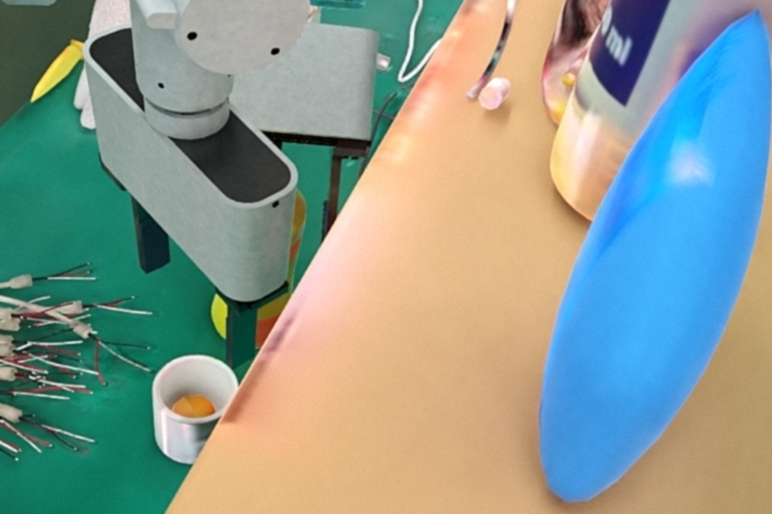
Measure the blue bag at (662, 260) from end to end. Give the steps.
True size ≈ 17.4 cm
Opposite edges: (568, 501), (760, 14)
Size in the image = √((760 - 568)² + (501 - 14)²) = 523 px
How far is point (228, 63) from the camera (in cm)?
45.8
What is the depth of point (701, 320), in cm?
30.5
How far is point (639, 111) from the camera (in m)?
0.40
